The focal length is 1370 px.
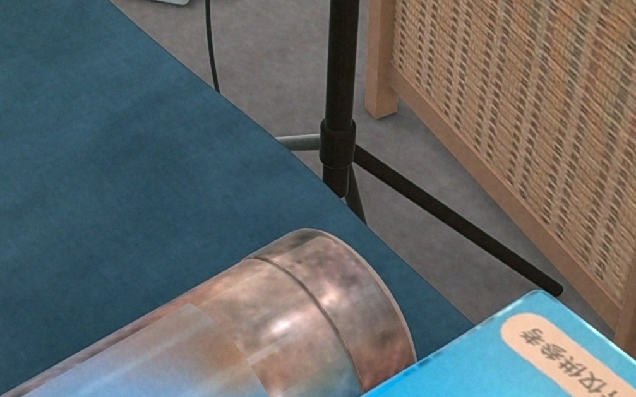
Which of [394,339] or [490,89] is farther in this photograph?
[490,89]

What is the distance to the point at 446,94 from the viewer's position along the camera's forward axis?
143.6 centimetres

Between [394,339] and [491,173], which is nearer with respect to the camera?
[394,339]

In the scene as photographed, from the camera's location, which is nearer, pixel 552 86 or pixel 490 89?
pixel 552 86

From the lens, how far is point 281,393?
32.9cm

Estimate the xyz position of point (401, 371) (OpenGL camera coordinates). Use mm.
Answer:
(21, -44, -348)

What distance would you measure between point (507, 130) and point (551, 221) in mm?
99

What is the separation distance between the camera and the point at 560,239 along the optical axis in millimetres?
1330

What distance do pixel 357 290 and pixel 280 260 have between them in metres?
0.022

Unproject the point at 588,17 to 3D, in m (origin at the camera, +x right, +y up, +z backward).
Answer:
(0.230, 0.154, -1.167)

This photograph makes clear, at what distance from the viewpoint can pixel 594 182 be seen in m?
1.243

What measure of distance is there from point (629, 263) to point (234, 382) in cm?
96.1

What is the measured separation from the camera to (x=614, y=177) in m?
1.213

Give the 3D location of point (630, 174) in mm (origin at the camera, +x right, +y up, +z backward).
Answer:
(271, 21, -1191)

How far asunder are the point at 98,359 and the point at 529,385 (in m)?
0.104

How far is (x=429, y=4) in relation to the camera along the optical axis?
4.600ft

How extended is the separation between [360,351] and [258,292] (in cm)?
2.9

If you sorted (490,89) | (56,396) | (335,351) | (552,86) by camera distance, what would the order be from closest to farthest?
(56,396)
(335,351)
(552,86)
(490,89)

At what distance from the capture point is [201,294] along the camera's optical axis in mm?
345

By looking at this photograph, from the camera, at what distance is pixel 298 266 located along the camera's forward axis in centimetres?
34.8

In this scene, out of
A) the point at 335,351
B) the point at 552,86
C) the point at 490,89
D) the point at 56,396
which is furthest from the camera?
the point at 490,89

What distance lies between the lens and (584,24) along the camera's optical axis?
117.5 cm

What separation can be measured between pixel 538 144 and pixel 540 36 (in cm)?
11.7
